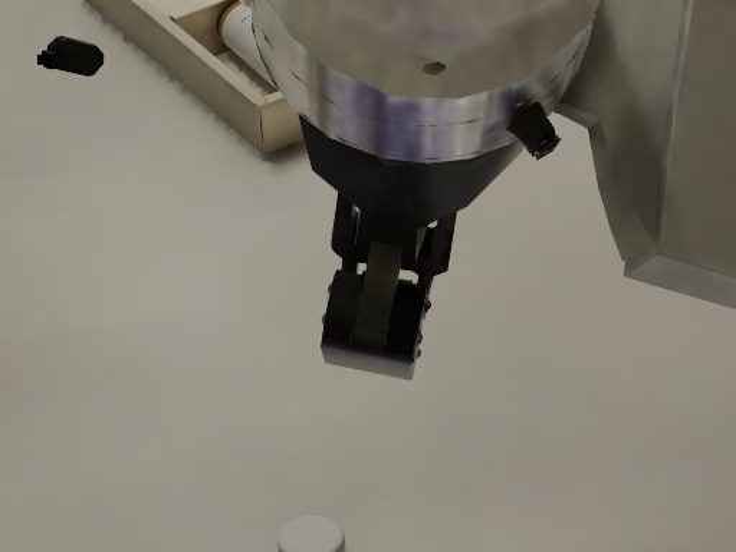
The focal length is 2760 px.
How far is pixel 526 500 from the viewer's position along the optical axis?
3.317 feet

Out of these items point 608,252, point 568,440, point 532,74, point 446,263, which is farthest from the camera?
point 608,252

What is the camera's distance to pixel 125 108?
1.24 meters

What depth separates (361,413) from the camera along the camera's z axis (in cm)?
105.8

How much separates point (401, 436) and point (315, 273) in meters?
0.11

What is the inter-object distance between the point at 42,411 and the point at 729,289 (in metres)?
0.44

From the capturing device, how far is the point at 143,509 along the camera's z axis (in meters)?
1.02

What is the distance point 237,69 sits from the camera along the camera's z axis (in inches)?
49.49

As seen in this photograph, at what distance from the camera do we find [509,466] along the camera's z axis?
1027 millimetres

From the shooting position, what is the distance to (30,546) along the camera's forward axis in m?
1.01

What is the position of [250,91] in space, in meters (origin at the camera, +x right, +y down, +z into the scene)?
(-0.051, -0.080, 1.194)

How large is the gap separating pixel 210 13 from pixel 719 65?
1.922 ft

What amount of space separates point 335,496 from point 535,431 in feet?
0.27

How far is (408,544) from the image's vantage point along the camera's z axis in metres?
1.00

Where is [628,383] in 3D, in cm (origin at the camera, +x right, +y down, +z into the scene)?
(10.0, 4.1, 106.1)

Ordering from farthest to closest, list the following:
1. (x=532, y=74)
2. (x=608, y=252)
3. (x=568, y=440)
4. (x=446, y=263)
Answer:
(x=608, y=252)
(x=568, y=440)
(x=446, y=263)
(x=532, y=74)

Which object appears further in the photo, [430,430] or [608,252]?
[608,252]

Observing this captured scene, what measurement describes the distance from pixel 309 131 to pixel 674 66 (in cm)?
10.1

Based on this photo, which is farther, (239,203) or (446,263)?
(239,203)

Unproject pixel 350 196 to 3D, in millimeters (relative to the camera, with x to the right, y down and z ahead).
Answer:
(-5, -22, 749)

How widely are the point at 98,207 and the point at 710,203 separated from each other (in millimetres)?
532

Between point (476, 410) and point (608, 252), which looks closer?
point (476, 410)

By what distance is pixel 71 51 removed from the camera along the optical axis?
63.0 centimetres
